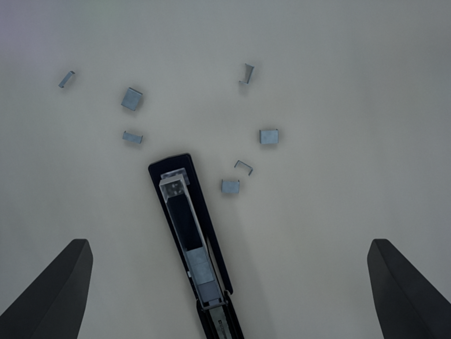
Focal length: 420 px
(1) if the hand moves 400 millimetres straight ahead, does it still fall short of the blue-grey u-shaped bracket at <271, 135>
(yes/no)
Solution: No
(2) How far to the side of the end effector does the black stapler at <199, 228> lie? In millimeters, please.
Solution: left 19
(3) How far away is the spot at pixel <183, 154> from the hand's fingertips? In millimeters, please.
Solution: 177
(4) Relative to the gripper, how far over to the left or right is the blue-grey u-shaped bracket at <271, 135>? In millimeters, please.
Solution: right 31
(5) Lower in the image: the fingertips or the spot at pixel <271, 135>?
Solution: The fingertips
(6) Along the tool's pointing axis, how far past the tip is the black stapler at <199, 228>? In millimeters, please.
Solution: 115
